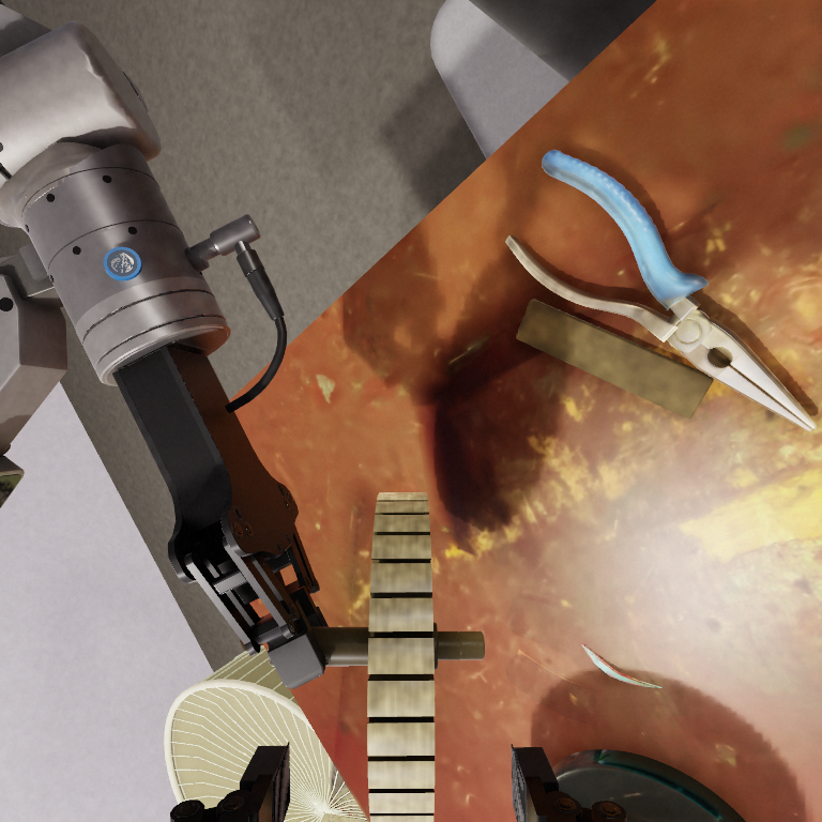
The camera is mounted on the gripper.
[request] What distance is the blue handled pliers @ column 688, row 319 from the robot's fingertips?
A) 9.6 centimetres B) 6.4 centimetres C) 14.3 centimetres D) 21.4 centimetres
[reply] D) 21.4 centimetres
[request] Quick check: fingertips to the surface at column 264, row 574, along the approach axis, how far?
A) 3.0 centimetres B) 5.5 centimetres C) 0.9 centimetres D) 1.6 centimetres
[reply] B) 5.5 centimetres
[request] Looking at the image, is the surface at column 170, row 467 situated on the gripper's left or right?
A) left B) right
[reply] A) left
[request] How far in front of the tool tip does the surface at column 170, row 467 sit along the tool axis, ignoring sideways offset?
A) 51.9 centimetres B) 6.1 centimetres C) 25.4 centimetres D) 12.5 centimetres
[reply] B) 6.1 centimetres
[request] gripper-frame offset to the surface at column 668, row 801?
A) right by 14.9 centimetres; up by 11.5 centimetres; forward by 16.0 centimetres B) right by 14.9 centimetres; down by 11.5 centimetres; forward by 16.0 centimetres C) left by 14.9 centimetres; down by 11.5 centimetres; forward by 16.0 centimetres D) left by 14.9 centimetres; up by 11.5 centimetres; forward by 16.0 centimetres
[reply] B) right by 14.9 centimetres; down by 11.5 centimetres; forward by 16.0 centimetres
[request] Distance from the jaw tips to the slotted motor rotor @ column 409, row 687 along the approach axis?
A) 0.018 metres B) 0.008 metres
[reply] A) 0.018 metres
